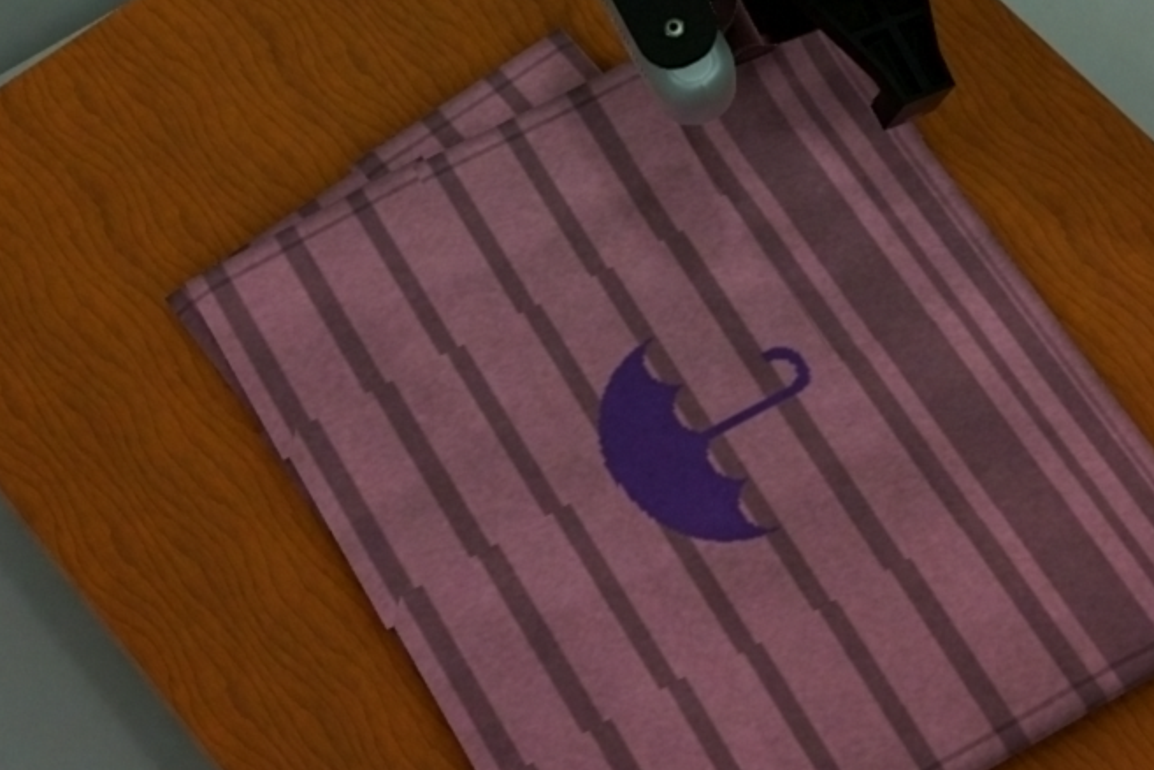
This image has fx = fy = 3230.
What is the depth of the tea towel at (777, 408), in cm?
102.4
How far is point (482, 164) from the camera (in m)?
1.052
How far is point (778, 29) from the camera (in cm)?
100.2
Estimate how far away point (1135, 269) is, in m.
1.037
